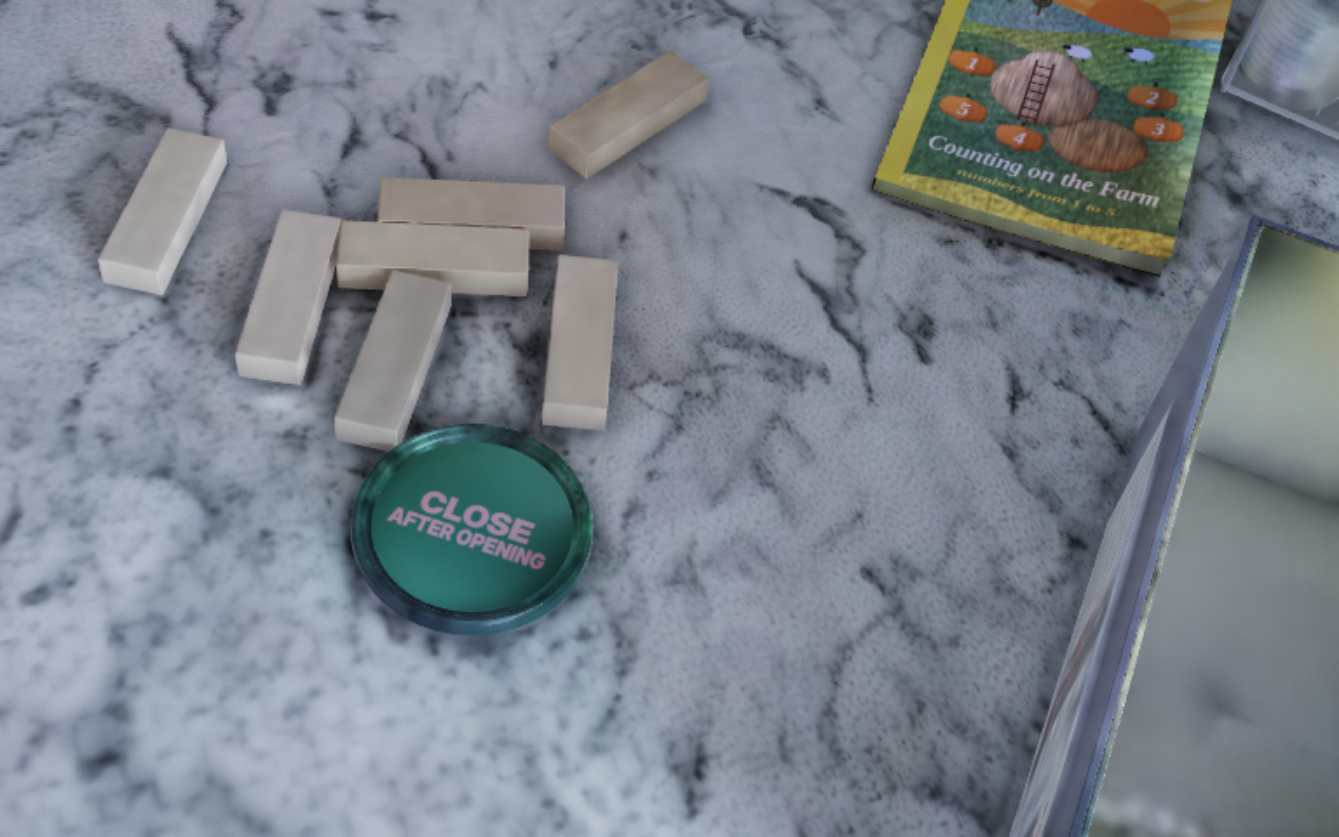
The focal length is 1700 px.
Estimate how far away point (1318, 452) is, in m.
0.647
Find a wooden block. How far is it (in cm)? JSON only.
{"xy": [588, 299], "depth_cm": 66.8}
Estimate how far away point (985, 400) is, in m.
0.679
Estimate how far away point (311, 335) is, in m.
0.651
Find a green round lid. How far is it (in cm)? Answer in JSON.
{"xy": [508, 541], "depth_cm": 61.1}
